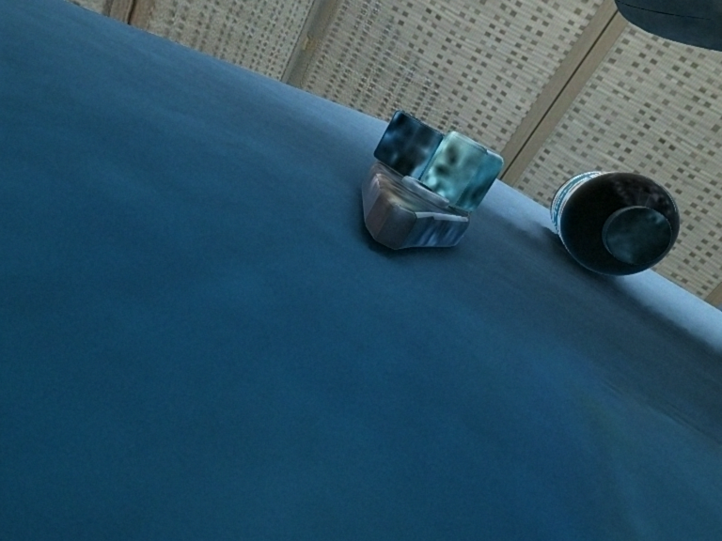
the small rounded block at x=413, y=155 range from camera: 15.1 cm
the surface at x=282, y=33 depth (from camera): 86.8 cm
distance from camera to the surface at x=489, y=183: 14.9 cm
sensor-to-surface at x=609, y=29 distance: 82.4 cm
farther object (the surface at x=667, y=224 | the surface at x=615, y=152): The surface at x=615, y=152
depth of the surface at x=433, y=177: 14.7 cm
